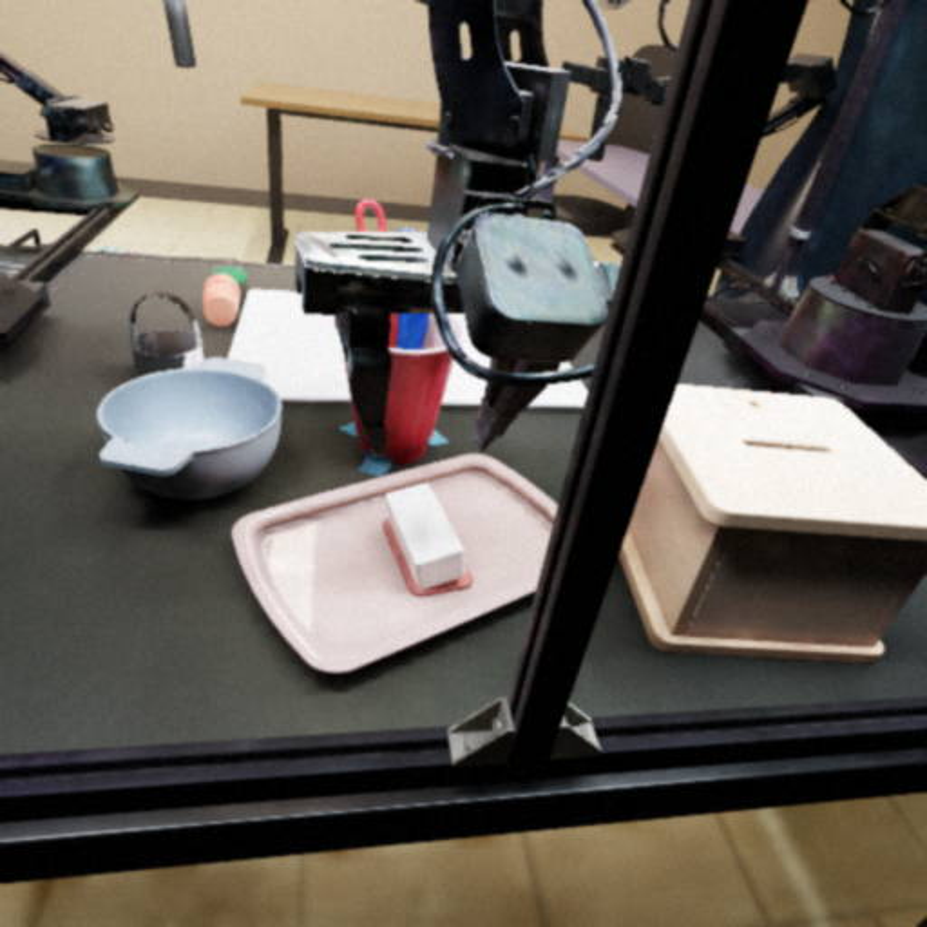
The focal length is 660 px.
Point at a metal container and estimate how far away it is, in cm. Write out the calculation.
Position in the image: (183, 343)
Opposite edges: (130, 337), (197, 325)
Apparent span = √((197 - 130)² + (337 - 325)²) = 68 px
True span ≈ 6.2 cm
Distance from the camera = focal length · true span / apparent span = 660 · 6.2 / 68 = 60.2 cm
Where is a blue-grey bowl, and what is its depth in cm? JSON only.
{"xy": [162, 417], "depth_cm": 50.8}
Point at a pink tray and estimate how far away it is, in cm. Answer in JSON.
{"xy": [344, 598], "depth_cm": 39.9}
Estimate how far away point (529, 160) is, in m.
0.261
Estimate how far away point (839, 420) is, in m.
0.444
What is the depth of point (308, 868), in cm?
97.5
